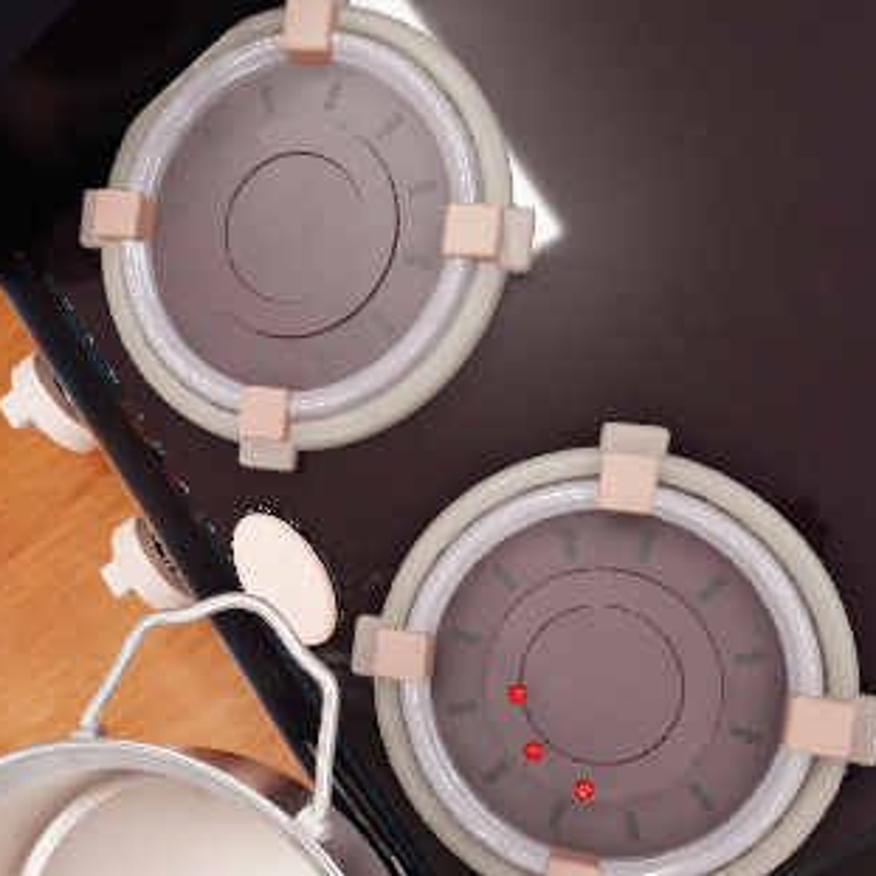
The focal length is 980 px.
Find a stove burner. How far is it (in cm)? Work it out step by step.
Pixel: (297, 283)
Edges: (152, 388), (467, 73)
Size in pixels = sqrt((467 - 152)**2 + (388 - 73)**2) = 445 px
True size ~ 8.7 cm
Depth = focal length * true size / size in pixels = 980 * 8.7 / 445 = 19.2 cm
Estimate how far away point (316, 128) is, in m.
0.19
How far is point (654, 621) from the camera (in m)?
0.18
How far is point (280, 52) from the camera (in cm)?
19.3
